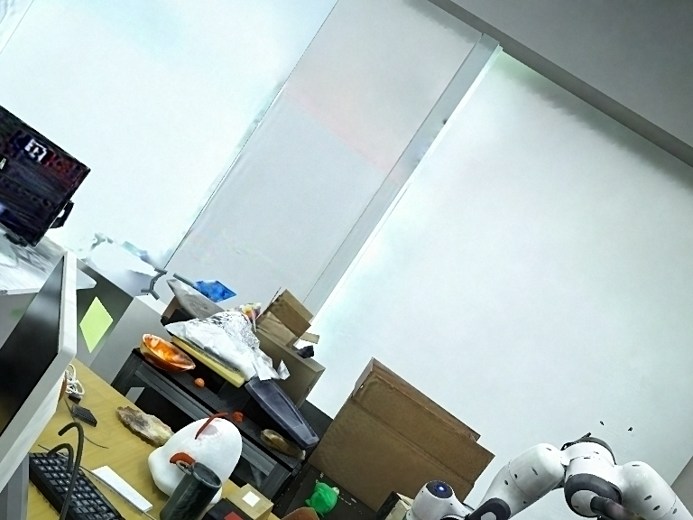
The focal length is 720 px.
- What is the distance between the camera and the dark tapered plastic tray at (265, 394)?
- 2.33m
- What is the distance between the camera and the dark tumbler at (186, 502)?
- 1.50m
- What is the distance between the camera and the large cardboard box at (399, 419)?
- 2.49m
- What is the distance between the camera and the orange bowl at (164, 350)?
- 2.29m
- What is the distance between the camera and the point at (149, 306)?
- 3.04m
